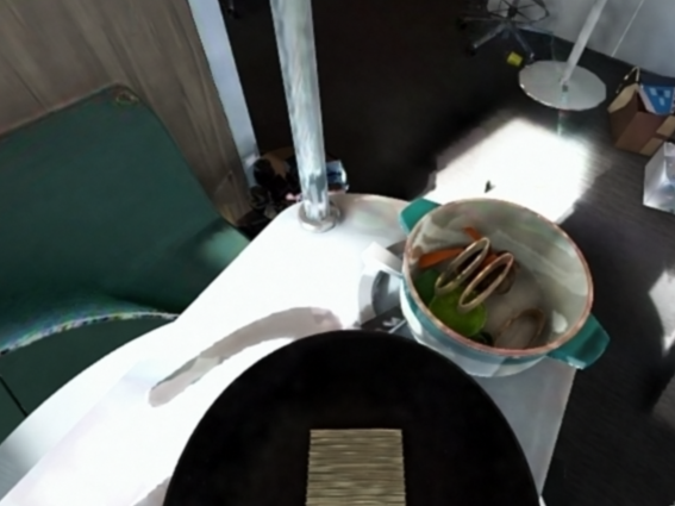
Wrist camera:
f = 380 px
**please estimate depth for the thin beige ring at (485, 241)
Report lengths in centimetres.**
approx. 27.7 centimeters

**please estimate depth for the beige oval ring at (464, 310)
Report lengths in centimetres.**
approx. 25.5 centimeters

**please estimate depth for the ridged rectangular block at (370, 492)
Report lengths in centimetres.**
approx. 21.8 centimeters

